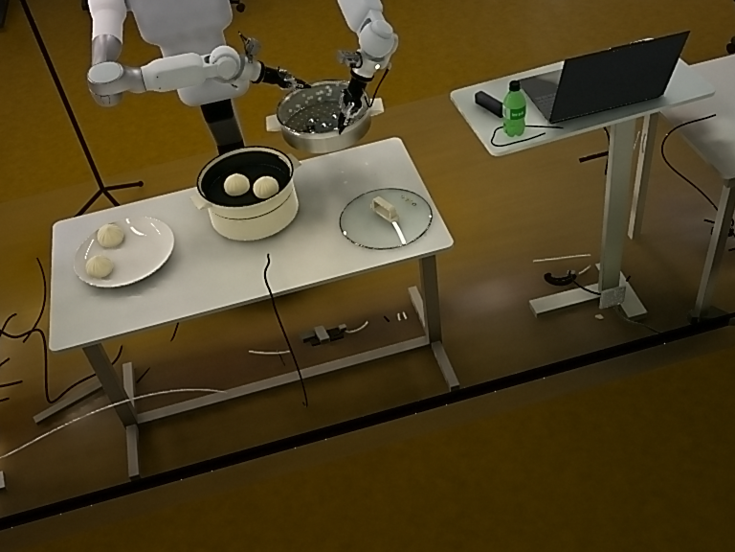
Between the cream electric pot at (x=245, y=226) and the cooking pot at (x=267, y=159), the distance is 0.27 m.
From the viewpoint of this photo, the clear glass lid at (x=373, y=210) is 2.55 m away.
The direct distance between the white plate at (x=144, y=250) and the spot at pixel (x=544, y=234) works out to 1.72 m.
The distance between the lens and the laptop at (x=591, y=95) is 2.39 m.
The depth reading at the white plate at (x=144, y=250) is 2.56 m.
